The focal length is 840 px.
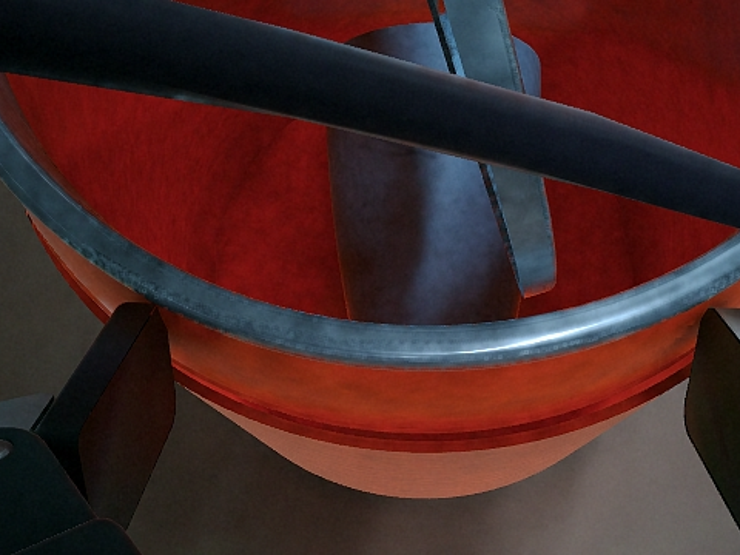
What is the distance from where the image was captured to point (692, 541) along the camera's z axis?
30.2 cm

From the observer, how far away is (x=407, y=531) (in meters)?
0.308

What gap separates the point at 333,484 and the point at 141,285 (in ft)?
0.704

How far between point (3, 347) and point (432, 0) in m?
0.231

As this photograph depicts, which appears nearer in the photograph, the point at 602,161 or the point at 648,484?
the point at 602,161

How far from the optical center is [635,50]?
0.277 metres

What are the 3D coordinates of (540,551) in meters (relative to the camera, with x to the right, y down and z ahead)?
(0.062, 0.100, 0.303)

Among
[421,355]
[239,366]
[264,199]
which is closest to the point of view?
[421,355]

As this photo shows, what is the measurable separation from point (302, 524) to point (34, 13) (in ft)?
0.974

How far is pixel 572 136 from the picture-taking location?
2.08 inches

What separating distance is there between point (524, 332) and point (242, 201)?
24.6cm

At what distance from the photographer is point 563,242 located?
0.330 meters

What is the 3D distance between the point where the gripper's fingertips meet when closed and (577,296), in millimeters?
191

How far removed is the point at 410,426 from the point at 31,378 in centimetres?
23.6

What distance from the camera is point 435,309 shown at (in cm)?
26.4

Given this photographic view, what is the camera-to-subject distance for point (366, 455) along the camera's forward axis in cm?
16.0

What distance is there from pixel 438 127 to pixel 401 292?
220 mm

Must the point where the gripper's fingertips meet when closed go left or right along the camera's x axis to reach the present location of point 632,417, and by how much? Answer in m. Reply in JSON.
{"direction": "right", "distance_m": 0.092}

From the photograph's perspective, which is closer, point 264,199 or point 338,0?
point 338,0

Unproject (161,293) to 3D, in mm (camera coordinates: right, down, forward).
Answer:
(-28, 2, 115)

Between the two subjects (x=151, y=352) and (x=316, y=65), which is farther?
(x=151, y=352)

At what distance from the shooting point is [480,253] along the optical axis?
0.871 feet

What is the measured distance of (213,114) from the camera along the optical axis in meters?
0.310

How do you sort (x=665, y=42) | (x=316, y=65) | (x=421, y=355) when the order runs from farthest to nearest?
(x=665, y=42) → (x=421, y=355) → (x=316, y=65)

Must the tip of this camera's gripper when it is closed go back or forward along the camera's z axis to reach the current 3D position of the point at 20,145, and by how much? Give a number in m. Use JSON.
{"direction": "back", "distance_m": 0.024}

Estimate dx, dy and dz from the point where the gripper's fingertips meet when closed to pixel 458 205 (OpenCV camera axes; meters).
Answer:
(0.019, -0.030, 0.118)

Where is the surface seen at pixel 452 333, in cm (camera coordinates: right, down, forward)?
(1.1, 0.8, 11.1)
